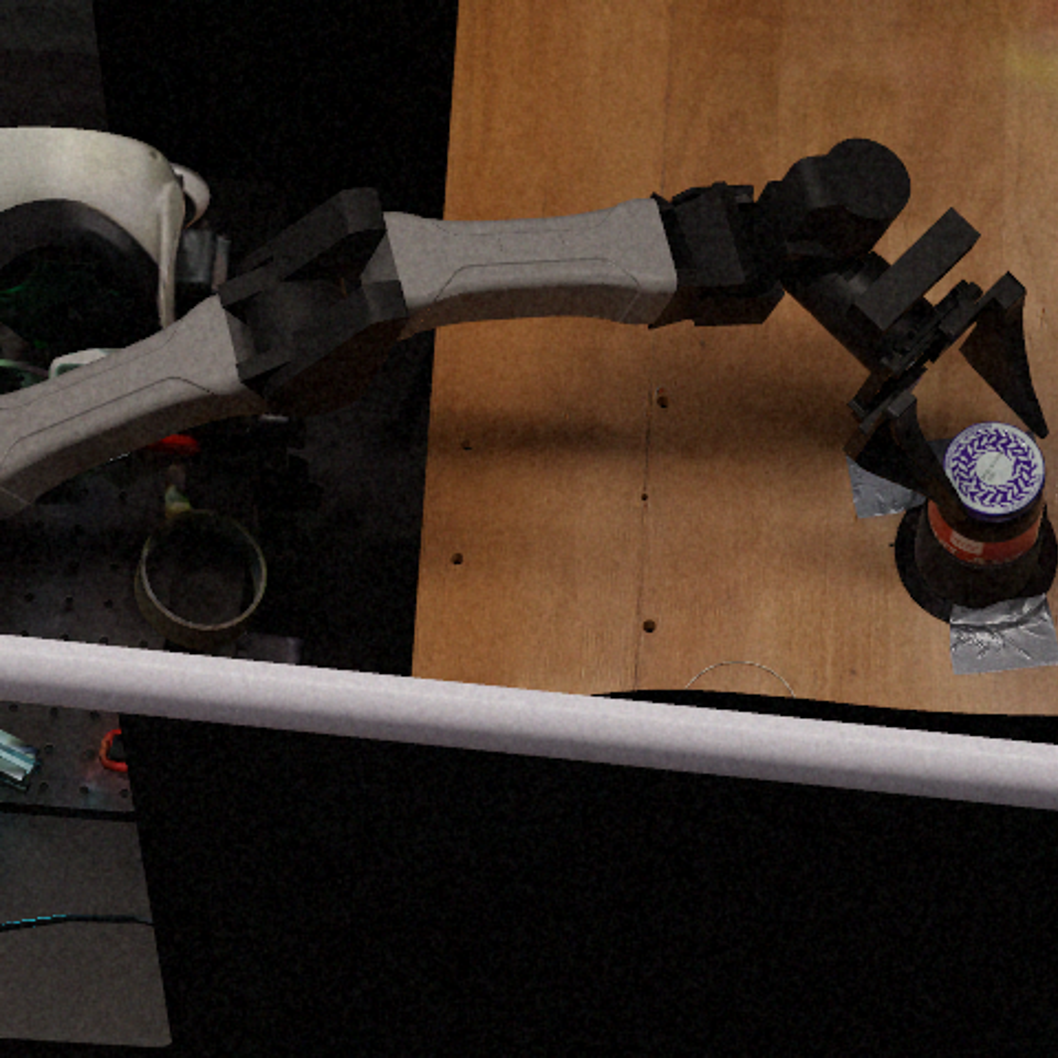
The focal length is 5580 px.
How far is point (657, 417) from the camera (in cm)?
364.4
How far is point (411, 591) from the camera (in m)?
4.516
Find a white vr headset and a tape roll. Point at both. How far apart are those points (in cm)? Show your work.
White vr headset: pixel (104, 203), depth ≈ 347.0 cm
Tape roll: pixel (195, 635), depth ≈ 355.8 cm
Difference in the image plane ≈ 27.4 cm
Depth difference = 355.8 - 347.0 = 8.8 cm
Total distance = √(difference in the image plane² + depth difference²) = √(27.4² + 8.8²) = 28.8 cm
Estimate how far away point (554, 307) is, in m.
3.383
